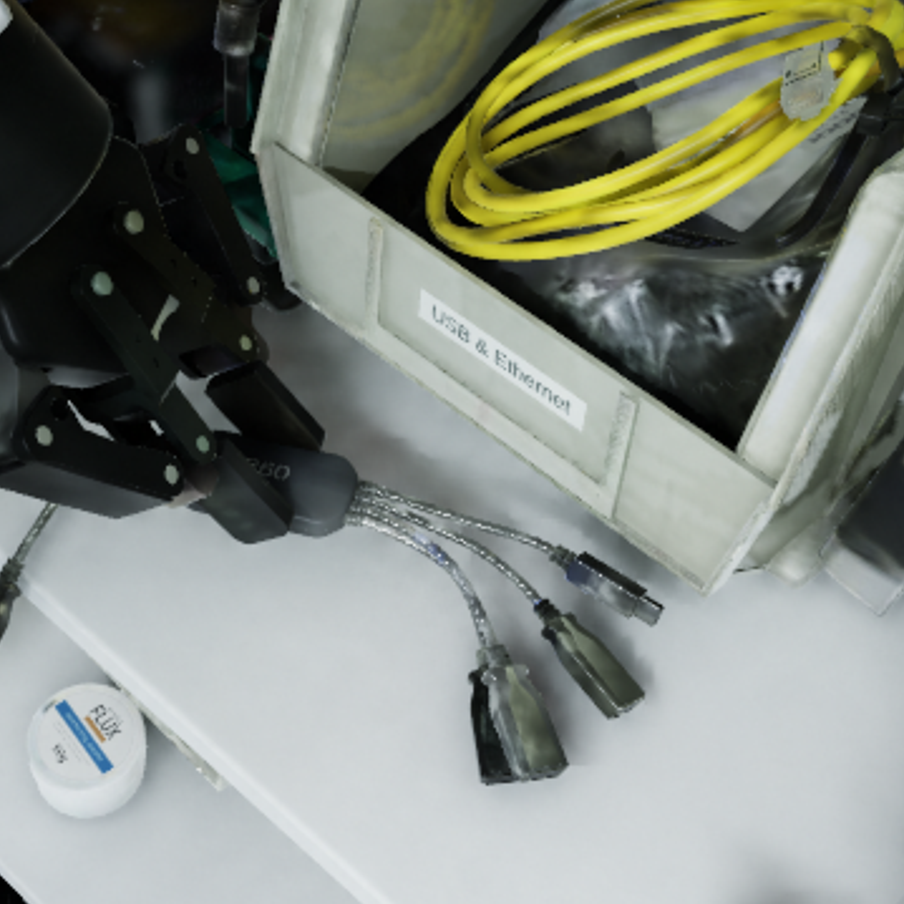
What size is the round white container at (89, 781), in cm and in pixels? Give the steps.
Physical span ≈ 6.5 cm
Edges: (86, 682), (86, 817)
Span in pixels = 817 − 682 = 135 px
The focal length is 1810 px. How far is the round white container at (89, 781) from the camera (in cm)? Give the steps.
Distance from the camera = focal length × physical span ÷ span in pixels = 1810 × 6.5 ÷ 135 = 87.1 cm
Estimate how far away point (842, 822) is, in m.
0.524
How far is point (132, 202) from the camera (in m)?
0.521
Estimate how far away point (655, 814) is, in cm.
52.5
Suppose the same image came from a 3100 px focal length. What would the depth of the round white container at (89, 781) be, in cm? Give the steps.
Distance from the camera = focal length × physical span ÷ span in pixels = 3100 × 6.5 ÷ 135 = 149.3 cm
